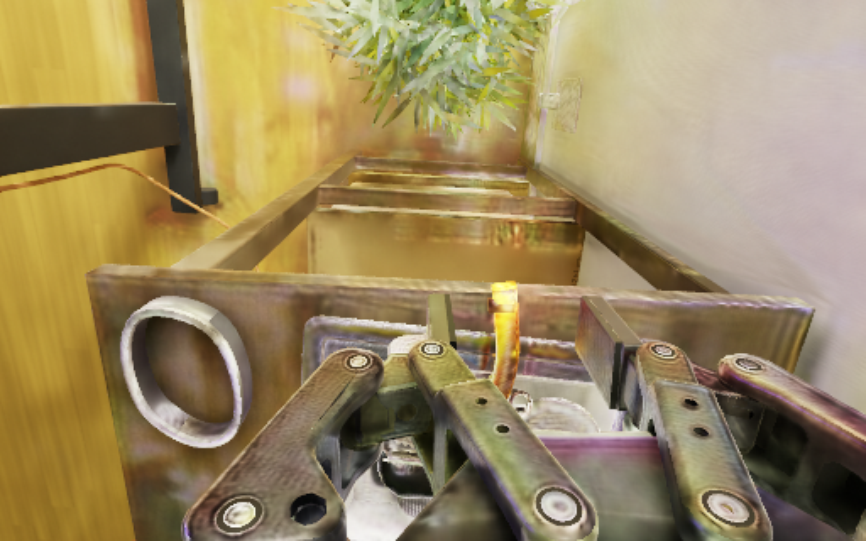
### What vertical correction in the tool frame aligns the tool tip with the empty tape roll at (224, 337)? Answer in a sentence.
You'd move 1.2 inches down.

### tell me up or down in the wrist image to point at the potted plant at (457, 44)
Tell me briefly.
Up, toward the potted plant.

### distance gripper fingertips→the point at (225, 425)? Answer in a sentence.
It measures 6.7 inches.

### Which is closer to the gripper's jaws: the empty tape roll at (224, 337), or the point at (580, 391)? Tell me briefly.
The point at (580, 391).

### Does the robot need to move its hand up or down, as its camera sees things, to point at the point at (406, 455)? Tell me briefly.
In the picture, down.

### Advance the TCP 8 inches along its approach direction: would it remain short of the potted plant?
yes

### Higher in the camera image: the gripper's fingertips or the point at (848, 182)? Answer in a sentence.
The point at (848, 182) is higher in the camera image.

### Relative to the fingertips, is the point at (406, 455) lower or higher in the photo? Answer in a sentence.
The point at (406, 455) is lower in the photo.

